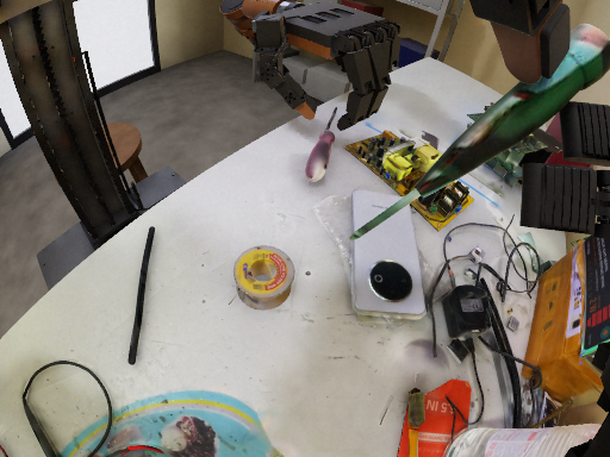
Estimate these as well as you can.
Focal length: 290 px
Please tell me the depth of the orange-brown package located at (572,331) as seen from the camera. 7.8 inches
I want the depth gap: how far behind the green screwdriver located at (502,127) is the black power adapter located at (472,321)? 6.9 inches
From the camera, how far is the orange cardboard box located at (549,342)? 9.1 inches
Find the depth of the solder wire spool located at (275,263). 10.7 inches
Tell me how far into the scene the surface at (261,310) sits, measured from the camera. 10.7 inches
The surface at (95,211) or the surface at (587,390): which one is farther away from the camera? the surface at (95,211)
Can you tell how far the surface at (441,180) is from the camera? 3.9 inches
